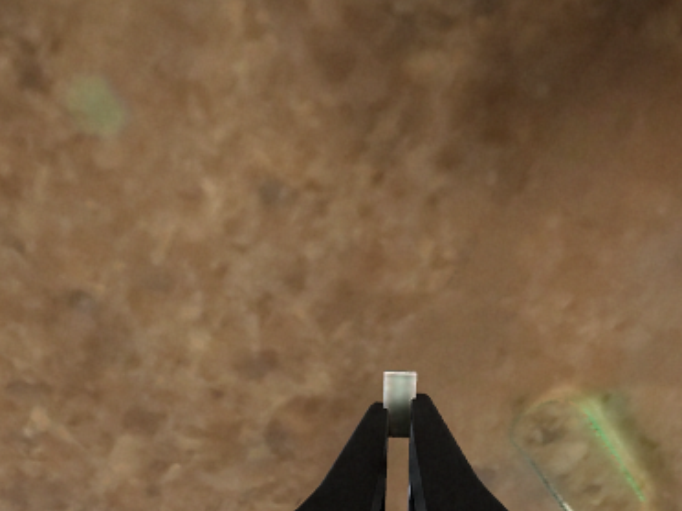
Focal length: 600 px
* **camera depth of the point at [371, 477]:** 0.083 m
* **front-most of the point at [389, 383], the point at [461, 510]:** the point at [461, 510]
* **lens-to-point at [455, 451] distance:** 0.085 m
